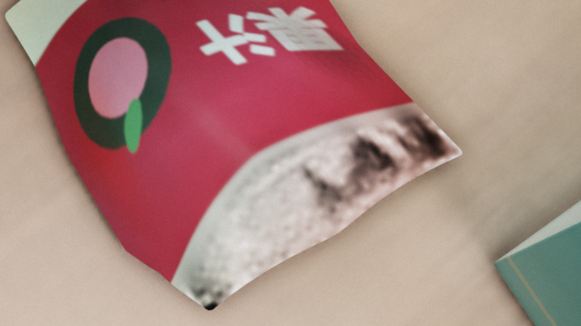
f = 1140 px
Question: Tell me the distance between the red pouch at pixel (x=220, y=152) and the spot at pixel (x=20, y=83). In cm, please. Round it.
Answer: 7 cm

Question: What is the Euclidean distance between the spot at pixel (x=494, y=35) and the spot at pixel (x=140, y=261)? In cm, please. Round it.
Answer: 13 cm

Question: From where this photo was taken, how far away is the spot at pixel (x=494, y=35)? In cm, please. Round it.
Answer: 35 cm

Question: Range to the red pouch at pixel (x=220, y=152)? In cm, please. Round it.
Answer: 30 cm

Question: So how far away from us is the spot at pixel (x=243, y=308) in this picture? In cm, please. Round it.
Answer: 32 cm

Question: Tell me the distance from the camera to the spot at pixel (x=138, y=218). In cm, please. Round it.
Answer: 31 cm

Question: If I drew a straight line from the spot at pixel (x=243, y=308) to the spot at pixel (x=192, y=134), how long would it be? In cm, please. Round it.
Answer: 5 cm

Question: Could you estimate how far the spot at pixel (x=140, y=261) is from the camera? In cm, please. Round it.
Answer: 32 cm

